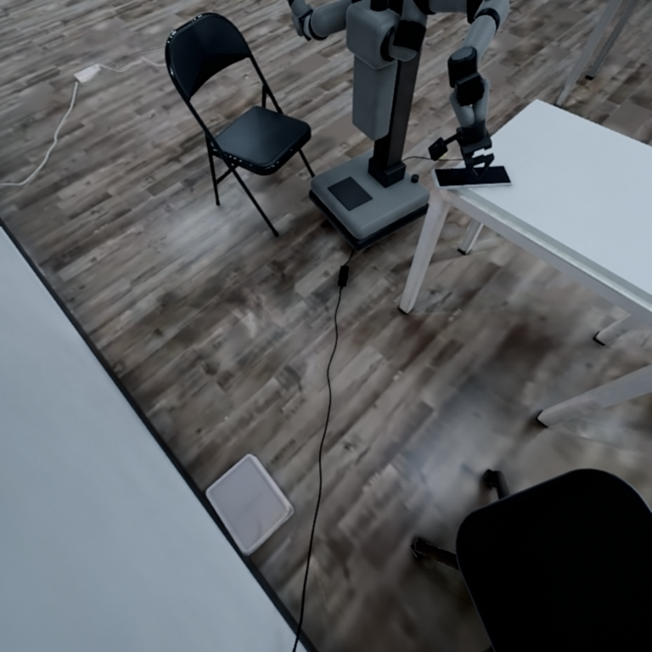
The black tablet at (444,181) appears at a camera distance of 0.936 metres.
Looking at the white box at (244,516) and the surface at (209,61), the camera sits closer to the white box at (244,516).
Measured from the camera, the surface at (241,541) is 1.132 metres away.
